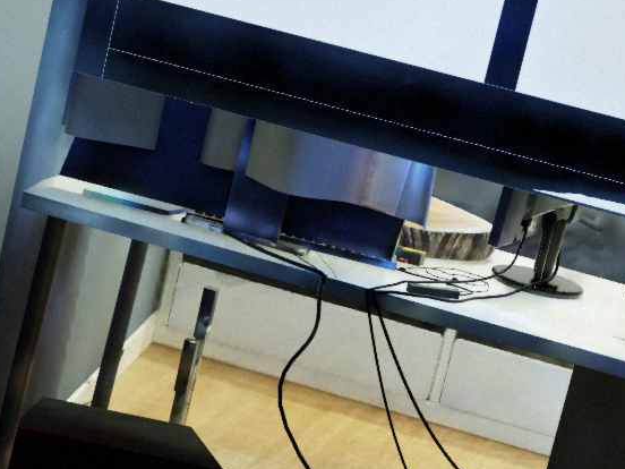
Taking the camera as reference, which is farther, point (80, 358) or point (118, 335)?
point (80, 358)

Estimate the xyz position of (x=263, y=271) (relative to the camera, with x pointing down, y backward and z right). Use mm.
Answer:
(69, -4260, -93)

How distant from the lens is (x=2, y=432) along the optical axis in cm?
448.7

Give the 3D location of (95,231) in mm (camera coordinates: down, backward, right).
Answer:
(-7, -5200, -499)

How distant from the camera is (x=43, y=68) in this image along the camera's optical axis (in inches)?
167.92

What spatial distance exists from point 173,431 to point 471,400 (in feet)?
4.851

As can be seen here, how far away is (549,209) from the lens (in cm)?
449.1

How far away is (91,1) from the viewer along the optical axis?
4250 mm

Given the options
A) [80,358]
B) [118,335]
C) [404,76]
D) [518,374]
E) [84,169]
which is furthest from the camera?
[518,374]

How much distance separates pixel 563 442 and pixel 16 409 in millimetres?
1080

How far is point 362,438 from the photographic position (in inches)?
233.30

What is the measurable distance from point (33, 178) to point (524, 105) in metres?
0.992

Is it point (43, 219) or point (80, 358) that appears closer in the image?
point (43, 219)

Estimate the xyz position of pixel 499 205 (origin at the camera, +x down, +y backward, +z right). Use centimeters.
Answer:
(-5.5, -433.4, 35.9)

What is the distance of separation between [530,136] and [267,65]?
0.505 metres

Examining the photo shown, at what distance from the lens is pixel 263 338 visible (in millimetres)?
6290

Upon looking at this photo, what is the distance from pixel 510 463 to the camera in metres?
6.019

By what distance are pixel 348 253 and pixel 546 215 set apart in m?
0.428

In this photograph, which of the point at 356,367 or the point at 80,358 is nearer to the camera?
the point at 80,358

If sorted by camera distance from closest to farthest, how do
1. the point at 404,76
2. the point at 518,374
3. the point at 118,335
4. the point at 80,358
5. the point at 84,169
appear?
1. the point at 404,76
2. the point at 84,169
3. the point at 118,335
4. the point at 80,358
5. the point at 518,374

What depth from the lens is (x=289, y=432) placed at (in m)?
4.278

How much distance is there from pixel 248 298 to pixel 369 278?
1.998 meters

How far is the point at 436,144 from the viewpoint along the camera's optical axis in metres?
4.135
